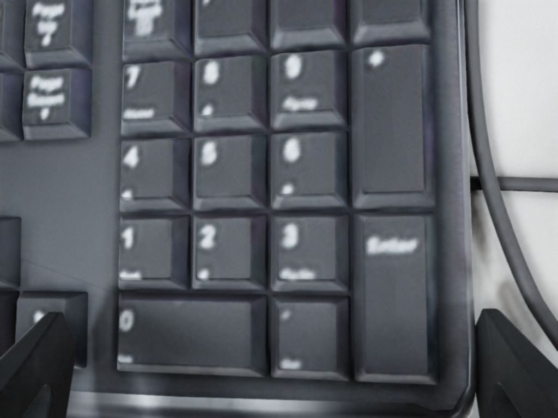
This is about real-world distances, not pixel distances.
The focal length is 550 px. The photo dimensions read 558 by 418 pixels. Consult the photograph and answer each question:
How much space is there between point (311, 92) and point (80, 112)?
0.192 feet

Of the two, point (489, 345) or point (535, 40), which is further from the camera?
point (535, 40)

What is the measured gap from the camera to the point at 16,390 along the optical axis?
0.099 meters

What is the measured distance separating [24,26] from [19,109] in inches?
0.87

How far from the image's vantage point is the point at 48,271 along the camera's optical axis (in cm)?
13.8

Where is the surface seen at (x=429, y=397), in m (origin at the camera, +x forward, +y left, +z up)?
(0.119, -0.033, -0.041)

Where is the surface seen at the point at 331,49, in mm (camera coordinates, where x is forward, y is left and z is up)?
(128, -12, 37)

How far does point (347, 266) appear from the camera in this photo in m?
0.123

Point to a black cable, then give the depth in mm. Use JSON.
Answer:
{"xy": [538, 308], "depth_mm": 122}

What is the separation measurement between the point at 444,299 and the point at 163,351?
0.064 m

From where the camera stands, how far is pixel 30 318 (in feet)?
0.434

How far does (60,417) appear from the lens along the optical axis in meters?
0.118

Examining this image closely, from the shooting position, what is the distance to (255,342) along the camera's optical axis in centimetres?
12.2

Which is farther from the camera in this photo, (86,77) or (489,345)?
(86,77)

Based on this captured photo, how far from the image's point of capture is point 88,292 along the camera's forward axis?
0.136 meters

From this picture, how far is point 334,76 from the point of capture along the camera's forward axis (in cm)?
12.2

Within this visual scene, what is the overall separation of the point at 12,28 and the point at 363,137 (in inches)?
3.74
